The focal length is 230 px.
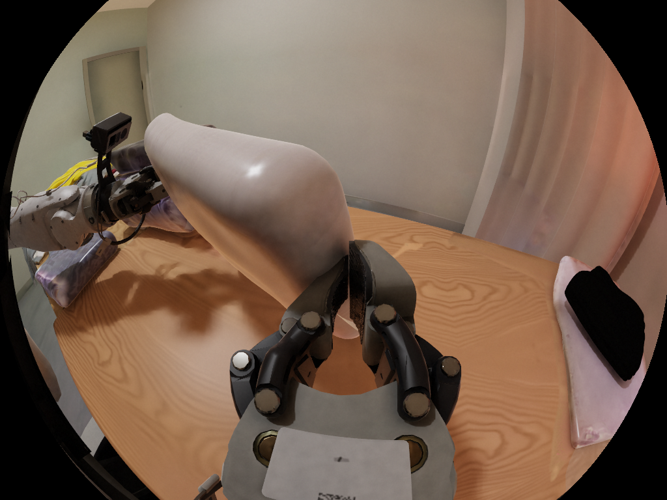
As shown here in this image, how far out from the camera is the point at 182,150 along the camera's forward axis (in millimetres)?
107

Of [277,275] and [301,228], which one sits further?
[277,275]

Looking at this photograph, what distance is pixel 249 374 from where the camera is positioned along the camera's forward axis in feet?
0.241

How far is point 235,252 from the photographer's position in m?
0.142

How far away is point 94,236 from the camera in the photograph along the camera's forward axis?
1.082 ft

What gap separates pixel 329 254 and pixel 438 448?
0.087m

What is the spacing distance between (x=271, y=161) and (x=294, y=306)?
60 mm

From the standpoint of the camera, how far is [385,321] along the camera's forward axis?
0.074 meters

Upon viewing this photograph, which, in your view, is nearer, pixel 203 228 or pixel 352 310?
pixel 352 310

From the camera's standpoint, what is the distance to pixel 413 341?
0.219ft

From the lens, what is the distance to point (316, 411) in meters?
0.058

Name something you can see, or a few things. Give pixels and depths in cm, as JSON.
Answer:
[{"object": "folded black cloth", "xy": [583, 290], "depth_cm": 21.9}]

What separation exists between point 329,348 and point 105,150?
34.7cm

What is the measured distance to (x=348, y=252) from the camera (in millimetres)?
120

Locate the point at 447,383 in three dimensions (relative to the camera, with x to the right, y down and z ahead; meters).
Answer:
(0.042, 0.048, 0.067)

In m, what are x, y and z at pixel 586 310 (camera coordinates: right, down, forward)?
(0.412, 0.099, 0.203)

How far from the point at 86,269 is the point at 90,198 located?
209 mm

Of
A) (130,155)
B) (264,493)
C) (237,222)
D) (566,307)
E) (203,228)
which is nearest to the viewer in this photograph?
(264,493)
